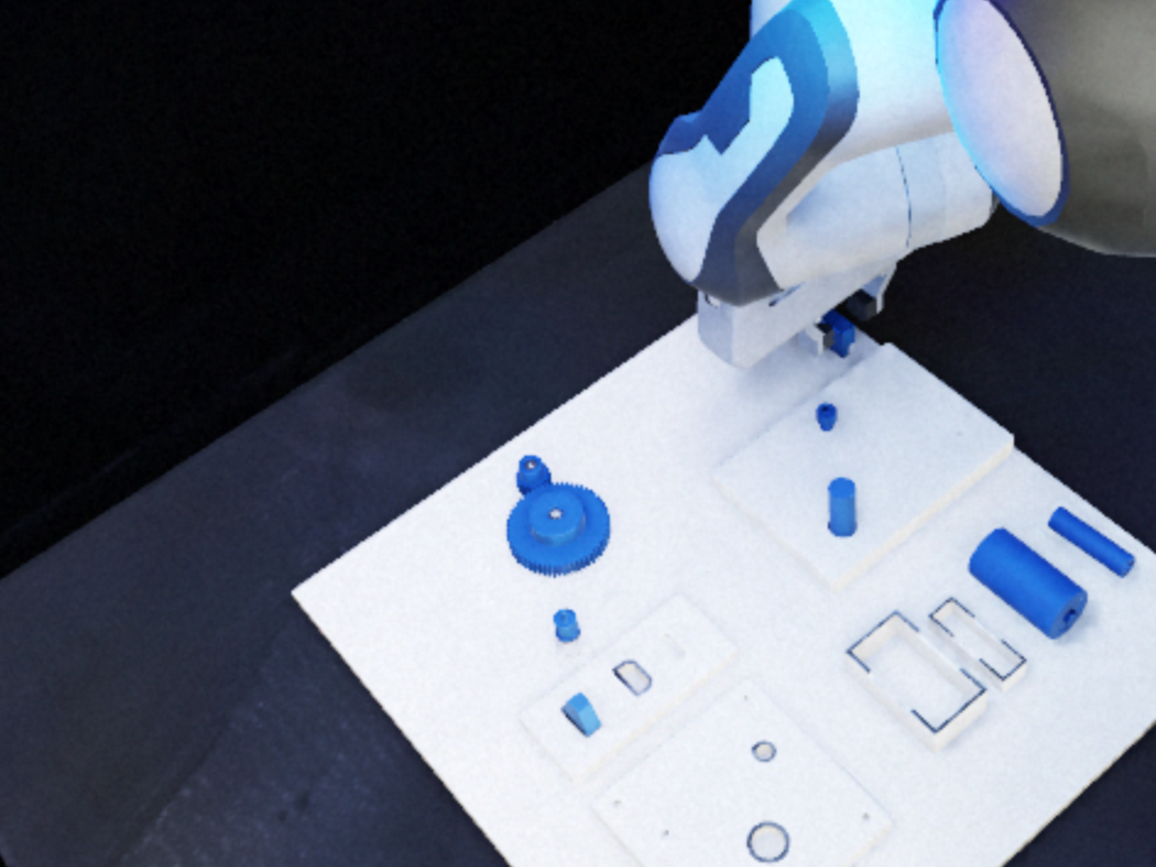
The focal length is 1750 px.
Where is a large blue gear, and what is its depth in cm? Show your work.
Pixel: (579, 549)
Edges: (512, 554), (605, 507)
Size in pixels = sqrt((605 - 512)^2 + (554 - 507)^2) = 104 px
Physical size: about 6.2 cm
Distance from the camera = focal length * physical size / size in pixels = 1750 * 6.2 / 104 = 104.3 cm
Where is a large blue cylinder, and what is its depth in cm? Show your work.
Pixel: (1024, 586)
Edges: (977, 544), (1077, 622)
Size in pixels = sqrt((1077 - 977)^2 + (622 - 544)^2) = 127 px
Physical size: about 6.6 cm
Distance from the camera = focal length * physical size / size in pixels = 1750 * 6.6 / 127 = 90.9 cm
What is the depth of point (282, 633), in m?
1.018
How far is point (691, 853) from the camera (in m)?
0.880
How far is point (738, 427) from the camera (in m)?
1.085
